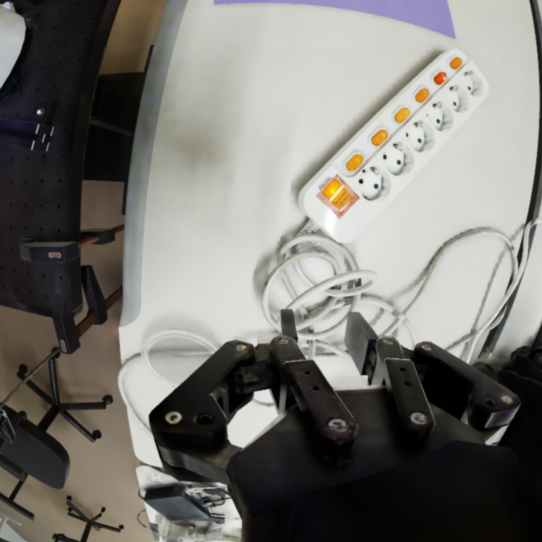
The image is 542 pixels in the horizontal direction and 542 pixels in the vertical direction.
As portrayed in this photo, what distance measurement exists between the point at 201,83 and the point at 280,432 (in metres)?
0.34

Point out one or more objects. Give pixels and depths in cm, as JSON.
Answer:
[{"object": "white power strip", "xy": [382, 163], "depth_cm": 28.1}, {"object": "tangled cables", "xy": [304, 297], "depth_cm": 26.8}]

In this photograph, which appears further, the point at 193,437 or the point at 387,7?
the point at 387,7

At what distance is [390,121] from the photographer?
27.2cm

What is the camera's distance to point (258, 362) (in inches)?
4.59

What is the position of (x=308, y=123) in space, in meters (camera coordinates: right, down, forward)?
(0.044, -0.170, 0.302)

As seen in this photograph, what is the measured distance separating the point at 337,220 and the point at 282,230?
0.07m

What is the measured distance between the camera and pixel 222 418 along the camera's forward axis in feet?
0.25

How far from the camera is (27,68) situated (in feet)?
0.69

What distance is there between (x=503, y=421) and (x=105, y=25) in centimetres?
47.4

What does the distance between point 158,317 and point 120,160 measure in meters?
0.75

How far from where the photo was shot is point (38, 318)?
1102mm

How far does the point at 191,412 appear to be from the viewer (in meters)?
0.08

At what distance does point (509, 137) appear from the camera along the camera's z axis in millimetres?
307

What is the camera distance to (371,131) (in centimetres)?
27.5

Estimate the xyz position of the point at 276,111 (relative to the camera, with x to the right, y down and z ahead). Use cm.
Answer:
(0.8, -18.1, 29.6)

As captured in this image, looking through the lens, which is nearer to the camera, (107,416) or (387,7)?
(387,7)
